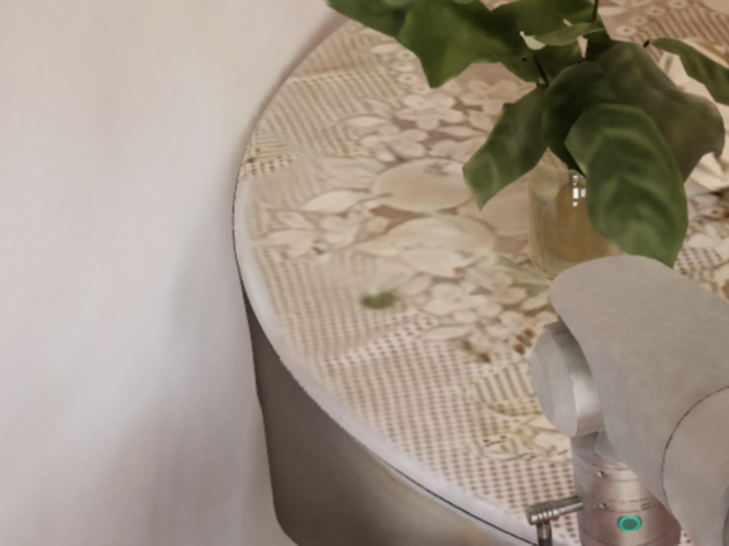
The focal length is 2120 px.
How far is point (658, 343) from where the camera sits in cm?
99.0

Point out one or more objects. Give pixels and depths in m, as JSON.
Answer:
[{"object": "leafy plant cutting", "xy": [624, 105], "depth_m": 1.565}]

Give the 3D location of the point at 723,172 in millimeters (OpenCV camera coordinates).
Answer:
(310, -87, 1830)

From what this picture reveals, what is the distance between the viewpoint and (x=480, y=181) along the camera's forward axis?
5.185 ft

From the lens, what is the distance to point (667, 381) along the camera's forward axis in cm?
97.1

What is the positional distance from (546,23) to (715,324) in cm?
69.1

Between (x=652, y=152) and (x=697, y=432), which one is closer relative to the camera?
(x=697, y=432)

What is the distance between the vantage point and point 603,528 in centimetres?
115.4

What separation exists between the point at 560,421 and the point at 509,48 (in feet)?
1.90

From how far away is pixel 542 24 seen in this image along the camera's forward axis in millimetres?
1651

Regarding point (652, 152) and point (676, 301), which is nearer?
point (676, 301)

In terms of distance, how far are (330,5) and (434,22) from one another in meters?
0.09

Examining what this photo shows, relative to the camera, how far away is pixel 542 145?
162.1 cm

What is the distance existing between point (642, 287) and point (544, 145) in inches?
22.58

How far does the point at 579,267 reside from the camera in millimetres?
1114

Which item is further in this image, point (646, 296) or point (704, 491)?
point (646, 296)

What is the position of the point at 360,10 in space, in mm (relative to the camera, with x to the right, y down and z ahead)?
(-3, -198, 1599)

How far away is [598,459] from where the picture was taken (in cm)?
112.5
